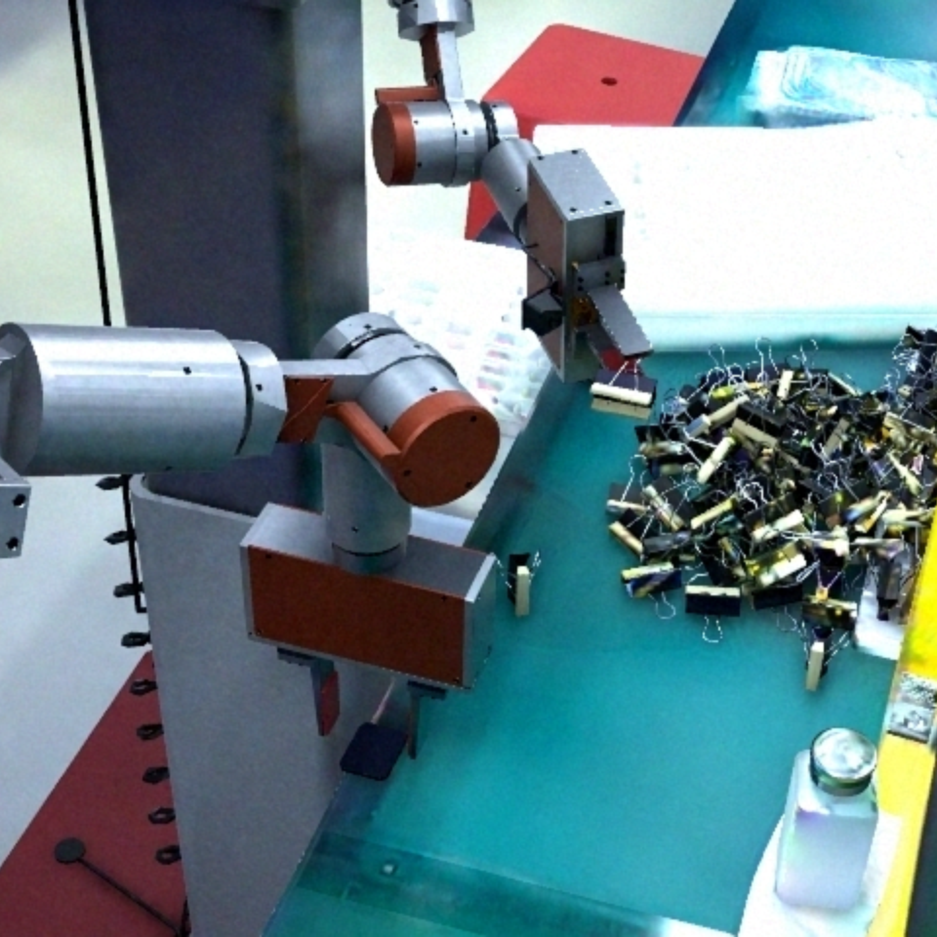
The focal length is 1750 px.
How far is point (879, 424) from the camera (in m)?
1.462
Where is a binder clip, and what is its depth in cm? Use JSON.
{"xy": [772, 428], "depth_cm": 144.3}
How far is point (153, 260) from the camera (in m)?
1.070
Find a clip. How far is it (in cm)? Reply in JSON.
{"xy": [641, 393], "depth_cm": 120.1}
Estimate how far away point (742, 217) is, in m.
1.676
